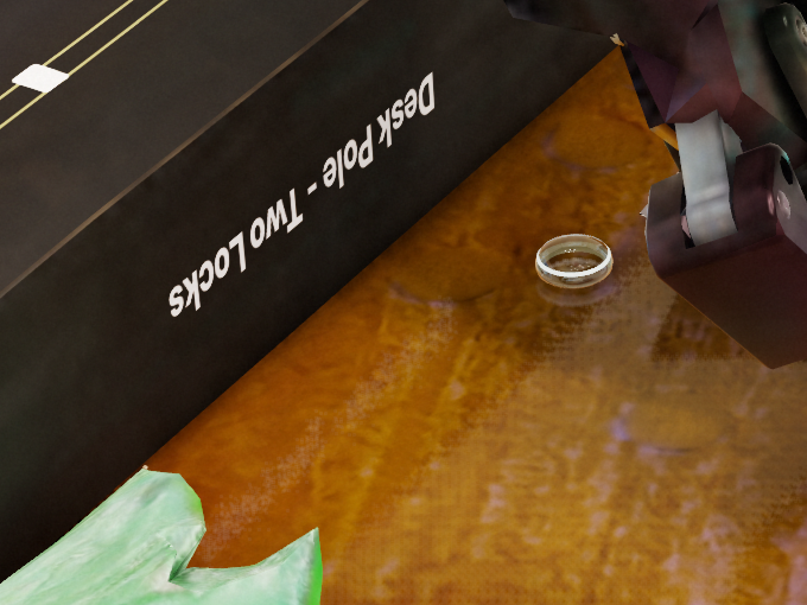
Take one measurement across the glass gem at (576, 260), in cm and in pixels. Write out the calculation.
Physical span: about 1.7 cm
Opposite edges: (535, 260), (613, 260)
Span in pixels = 613 - 535 = 78 px
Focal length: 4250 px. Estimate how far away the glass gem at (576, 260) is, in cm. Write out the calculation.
Depth = focal length * physical span / span in pixels = 4250 * 1.7 / 78 = 92.6 cm
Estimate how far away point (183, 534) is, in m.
0.834
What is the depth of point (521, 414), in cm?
91.3
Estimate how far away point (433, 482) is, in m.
0.895
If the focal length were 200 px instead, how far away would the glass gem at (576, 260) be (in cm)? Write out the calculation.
Depth = focal length * physical span / span in pixels = 200 * 1.7 / 78 = 4.4 cm
